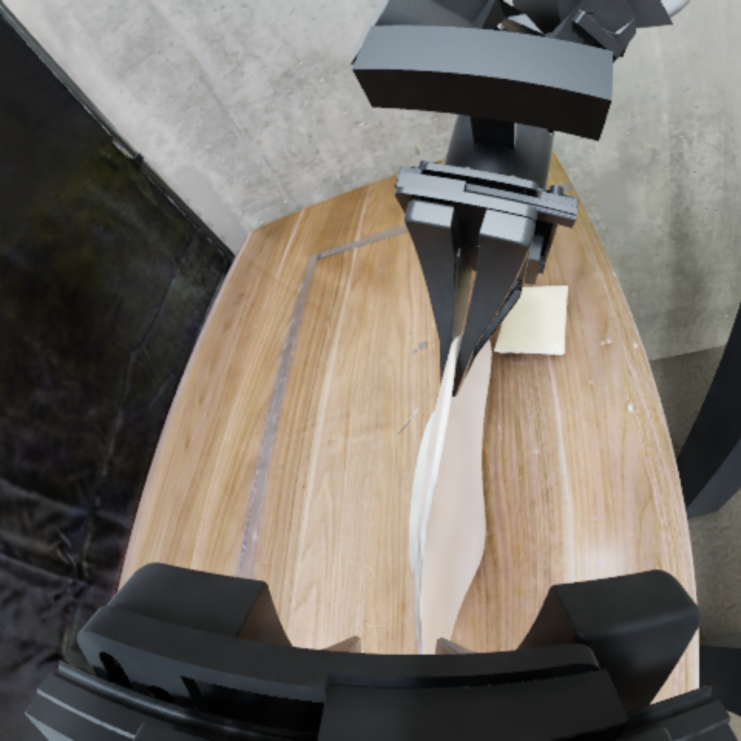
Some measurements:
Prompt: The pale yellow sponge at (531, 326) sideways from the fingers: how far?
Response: That's 147mm right.

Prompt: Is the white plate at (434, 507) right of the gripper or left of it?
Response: Right for the white plate at (434, 507).

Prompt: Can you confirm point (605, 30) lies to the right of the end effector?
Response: Yep

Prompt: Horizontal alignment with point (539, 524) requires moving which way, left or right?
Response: The answer is right.

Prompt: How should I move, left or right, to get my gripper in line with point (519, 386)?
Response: Hmm, right.

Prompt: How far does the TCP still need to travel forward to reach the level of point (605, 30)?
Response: Around 67mm forward.

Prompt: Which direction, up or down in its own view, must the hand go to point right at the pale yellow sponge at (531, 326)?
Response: Go up.

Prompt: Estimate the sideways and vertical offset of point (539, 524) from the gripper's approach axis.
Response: It's 127mm right and 80mm down.

